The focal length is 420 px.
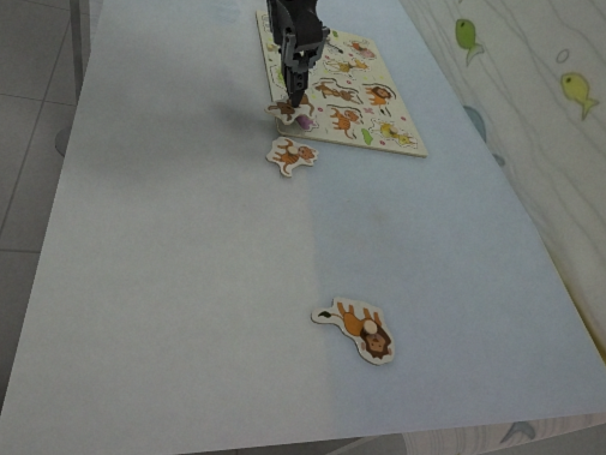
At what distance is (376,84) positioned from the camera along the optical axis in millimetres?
659

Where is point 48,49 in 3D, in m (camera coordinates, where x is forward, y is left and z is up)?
(1.512, 0.961, 0.671)

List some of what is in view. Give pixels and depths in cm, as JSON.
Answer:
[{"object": "wooden puzzle board", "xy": [336, 111], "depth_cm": 57.7}]

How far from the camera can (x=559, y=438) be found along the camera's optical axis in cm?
130.9

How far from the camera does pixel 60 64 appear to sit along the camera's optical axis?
58.65 inches

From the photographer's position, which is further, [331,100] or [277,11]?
[331,100]

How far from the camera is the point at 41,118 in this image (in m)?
1.314

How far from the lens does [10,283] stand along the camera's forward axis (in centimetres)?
98.7

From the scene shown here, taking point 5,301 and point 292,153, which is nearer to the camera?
point 292,153

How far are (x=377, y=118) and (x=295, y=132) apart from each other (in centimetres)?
14.6

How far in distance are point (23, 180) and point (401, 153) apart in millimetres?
1111

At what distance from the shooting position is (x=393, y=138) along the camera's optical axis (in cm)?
57.9

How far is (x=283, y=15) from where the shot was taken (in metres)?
0.394

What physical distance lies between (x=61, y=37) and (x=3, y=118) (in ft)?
1.675

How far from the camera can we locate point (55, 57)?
150.3 cm

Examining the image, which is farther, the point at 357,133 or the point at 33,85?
the point at 33,85

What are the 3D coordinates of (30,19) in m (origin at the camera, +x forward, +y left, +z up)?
(1.575, 1.076, 0.821)

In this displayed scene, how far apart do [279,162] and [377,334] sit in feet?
0.696
